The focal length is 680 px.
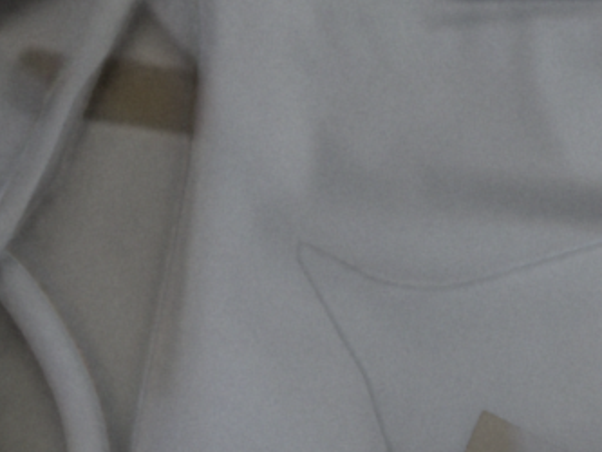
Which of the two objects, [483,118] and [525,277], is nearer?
[525,277]

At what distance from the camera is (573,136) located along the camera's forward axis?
25.8 cm

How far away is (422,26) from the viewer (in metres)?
0.284

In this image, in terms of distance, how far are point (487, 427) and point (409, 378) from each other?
31 millimetres

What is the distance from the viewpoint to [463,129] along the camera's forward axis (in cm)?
26.7

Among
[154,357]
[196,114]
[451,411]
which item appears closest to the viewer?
[451,411]

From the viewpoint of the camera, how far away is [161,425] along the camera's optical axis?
9.82 inches

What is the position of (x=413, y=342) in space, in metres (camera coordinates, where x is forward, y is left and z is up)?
(0.243, -0.040, -0.042)

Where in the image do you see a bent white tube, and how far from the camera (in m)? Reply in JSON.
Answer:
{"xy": [69, 366], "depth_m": 0.259}

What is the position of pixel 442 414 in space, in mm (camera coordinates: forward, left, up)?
(233, -49, -65)

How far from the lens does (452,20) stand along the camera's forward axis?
282 millimetres

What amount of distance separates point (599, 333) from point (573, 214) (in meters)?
0.046

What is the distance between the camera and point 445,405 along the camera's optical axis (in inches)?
9.21

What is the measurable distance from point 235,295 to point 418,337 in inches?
2.71

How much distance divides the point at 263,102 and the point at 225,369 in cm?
10.6

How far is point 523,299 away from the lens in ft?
0.787

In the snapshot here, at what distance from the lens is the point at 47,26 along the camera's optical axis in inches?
12.49
